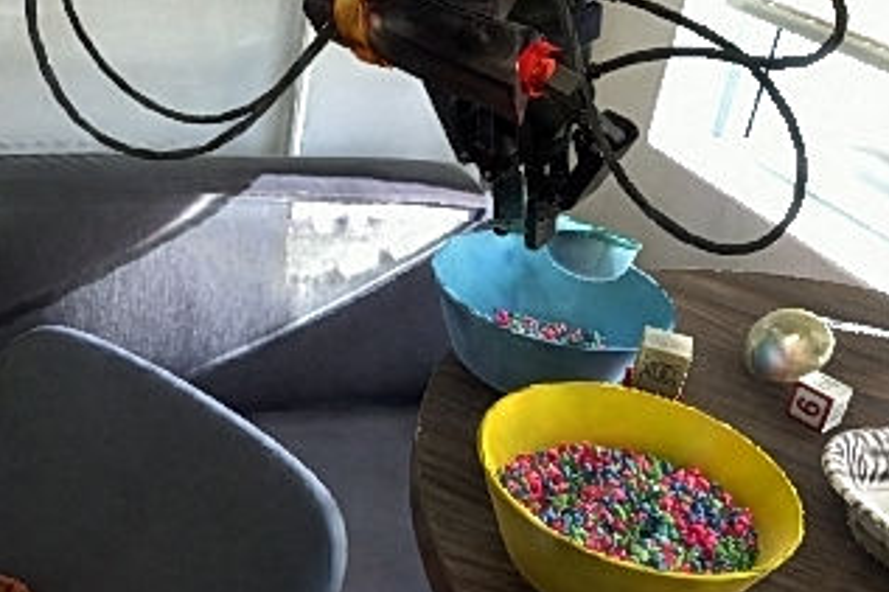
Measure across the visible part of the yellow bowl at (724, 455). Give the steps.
Real size ≈ 16.2 cm
Edge pixels: (479, 460), (782, 561)
Apparent size = √((782 − 479)² + (561 − 460)²) = 319 px
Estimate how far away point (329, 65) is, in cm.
214.9
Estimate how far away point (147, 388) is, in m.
1.218
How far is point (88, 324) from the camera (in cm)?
179.9
